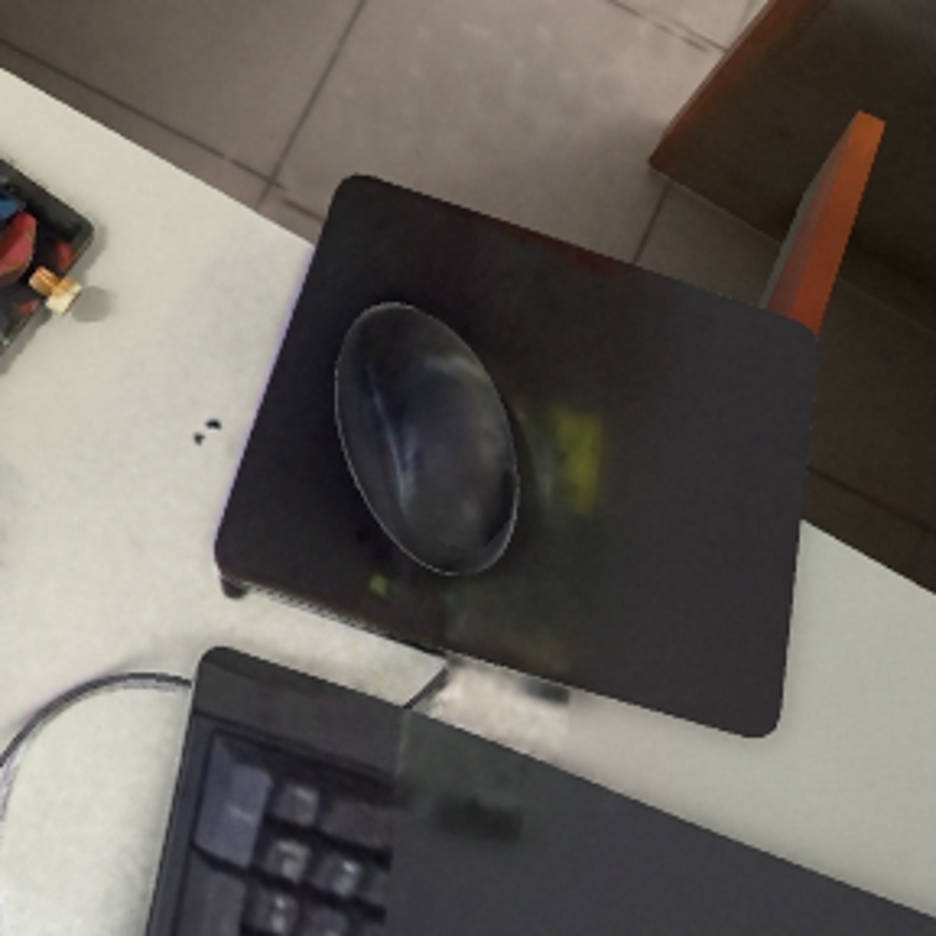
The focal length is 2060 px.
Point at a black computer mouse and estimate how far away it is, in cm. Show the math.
Location: (453, 502)
Edges: (382, 305), (471, 571)
Apparent size = sqrt((471 - 382)^2 + (571 - 305)^2) = 280 px
Physical size ≈ 11.3 cm
Depth = focal length * physical size / apparent size = 2060 * 11.3 / 280 = 83.1 cm
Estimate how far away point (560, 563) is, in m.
0.841
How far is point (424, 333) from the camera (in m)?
0.825
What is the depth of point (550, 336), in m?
0.863
